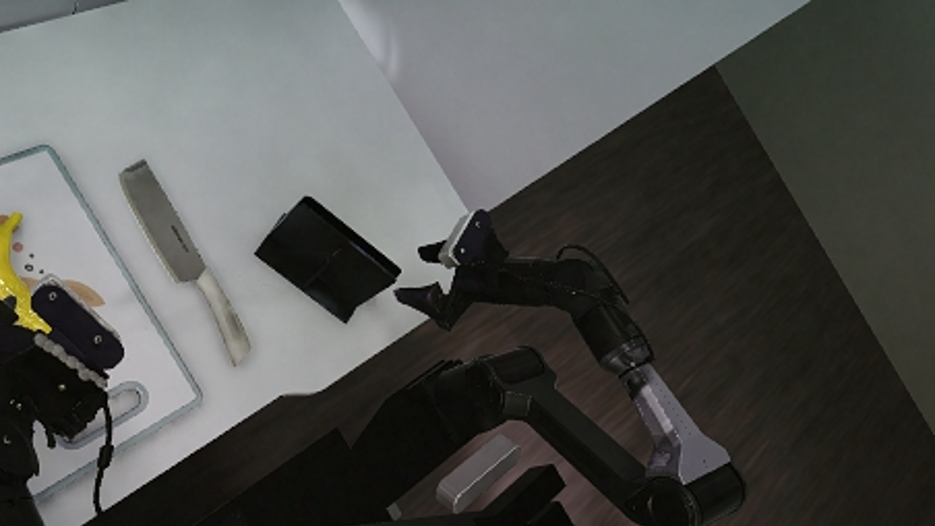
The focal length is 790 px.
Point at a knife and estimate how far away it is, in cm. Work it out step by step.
Position in the image: (172, 237)
Edge pixels: (127, 168), (241, 359)
Span in pixels = √((241 − 127)² + (359 − 168)²) = 222 px
Real span ≈ 28.5 cm
Distance = focal length × real span / span in pixels = 790 × 28.5 / 222 = 101.4 cm
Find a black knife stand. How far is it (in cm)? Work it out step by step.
Position in the image: (309, 226)
Edge pixels: (277, 221), (372, 297)
Span in pixels = √((372 − 277)² + (297 − 221)²) = 122 px
Real span ≈ 16.2 cm
Distance = focal length × real span / span in pixels = 790 × 16.2 / 122 = 104.9 cm
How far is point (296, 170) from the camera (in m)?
1.14
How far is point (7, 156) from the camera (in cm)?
93.5
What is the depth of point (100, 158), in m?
1.00
